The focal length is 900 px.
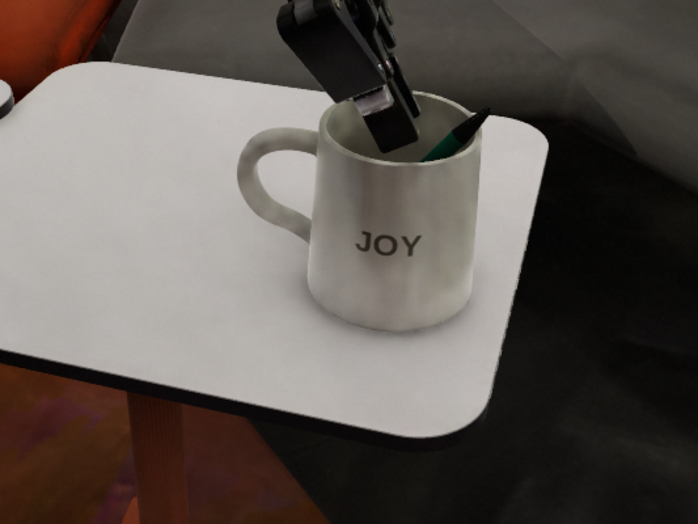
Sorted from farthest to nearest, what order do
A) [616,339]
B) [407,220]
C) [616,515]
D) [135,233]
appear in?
[616,339] > [616,515] > [135,233] > [407,220]

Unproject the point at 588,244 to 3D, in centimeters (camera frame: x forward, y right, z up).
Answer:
(169.0, 44.9, 3.3)

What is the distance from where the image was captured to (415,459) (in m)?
1.25

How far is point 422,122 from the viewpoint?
0.52 metres

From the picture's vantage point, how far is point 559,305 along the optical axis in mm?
1538

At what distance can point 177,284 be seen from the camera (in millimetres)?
534

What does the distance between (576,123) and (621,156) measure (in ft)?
2.43

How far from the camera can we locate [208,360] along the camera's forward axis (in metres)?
0.48

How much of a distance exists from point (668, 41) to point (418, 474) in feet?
2.33

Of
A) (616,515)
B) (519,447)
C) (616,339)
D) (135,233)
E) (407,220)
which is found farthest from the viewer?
(616,339)

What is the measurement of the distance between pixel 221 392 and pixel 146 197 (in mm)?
198

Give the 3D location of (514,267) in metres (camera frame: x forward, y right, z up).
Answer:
(0.558, 0.102, -0.004)

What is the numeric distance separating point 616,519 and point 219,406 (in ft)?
2.85

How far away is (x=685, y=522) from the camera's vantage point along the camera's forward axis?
3.871ft

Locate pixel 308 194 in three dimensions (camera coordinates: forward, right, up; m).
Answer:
(0.619, -0.028, 0.047)

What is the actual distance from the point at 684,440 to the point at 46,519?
2.909 feet

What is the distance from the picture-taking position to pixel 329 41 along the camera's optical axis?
1.271 ft

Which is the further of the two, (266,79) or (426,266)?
(266,79)

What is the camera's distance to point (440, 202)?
46.4cm

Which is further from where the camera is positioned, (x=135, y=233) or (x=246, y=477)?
(x=246, y=477)

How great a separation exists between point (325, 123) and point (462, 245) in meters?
0.10

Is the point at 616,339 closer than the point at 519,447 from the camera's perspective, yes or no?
No

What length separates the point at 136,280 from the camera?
1.757 ft
